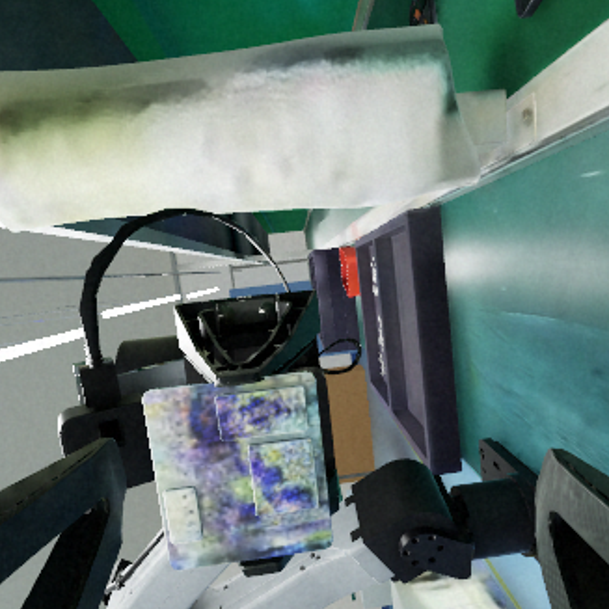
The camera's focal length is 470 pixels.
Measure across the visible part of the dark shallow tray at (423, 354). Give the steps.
Actual size ≈ 34.9 cm
Edges: (396, 216), (416, 454)
Size in the image = √((416 - 396)² + (454 - 216)²) = 239 px
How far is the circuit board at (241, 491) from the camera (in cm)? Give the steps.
Actual size ≈ 6.4 cm
Edges: (229, 387), (250, 560)
Size in the image = √((250 - 229)² + (560 - 387)²) = 174 px
Depth = focal length × actual size / size in the image = 470 × 6.4 / 174 = 17.3 cm
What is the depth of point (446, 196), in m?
0.574
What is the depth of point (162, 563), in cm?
37.3
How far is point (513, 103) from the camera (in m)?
0.375
